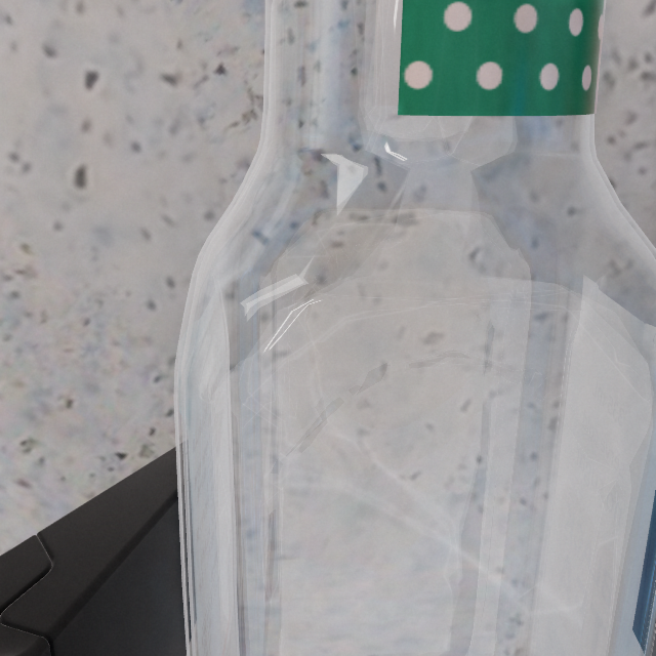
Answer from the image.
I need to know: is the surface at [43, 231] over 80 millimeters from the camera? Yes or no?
Yes.

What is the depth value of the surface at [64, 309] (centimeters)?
15.0 centimeters.

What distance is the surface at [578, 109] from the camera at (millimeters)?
71 millimeters.

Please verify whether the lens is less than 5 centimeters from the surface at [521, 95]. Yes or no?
No.

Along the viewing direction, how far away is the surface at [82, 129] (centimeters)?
13.8 centimeters.

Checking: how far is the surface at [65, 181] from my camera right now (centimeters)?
14.1 centimeters.

